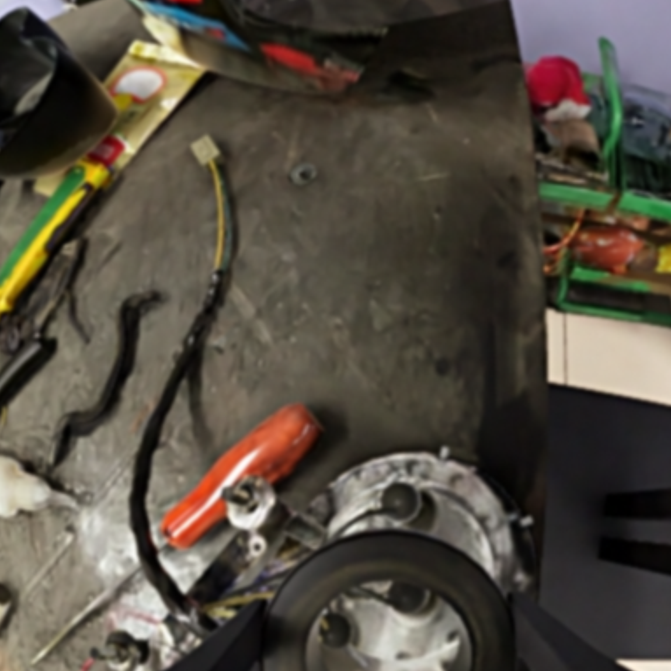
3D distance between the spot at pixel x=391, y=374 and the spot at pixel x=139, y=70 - 33.3 cm.
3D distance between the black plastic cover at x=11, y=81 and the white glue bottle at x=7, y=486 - 37.7 cm.
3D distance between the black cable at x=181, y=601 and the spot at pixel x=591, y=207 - 96.2 cm.
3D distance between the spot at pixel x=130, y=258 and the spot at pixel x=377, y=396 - 17.9 cm.
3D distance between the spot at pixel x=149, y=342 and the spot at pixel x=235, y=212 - 9.2 cm.
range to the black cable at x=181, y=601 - 14.1 cm.
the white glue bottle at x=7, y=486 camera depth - 23.3 cm.
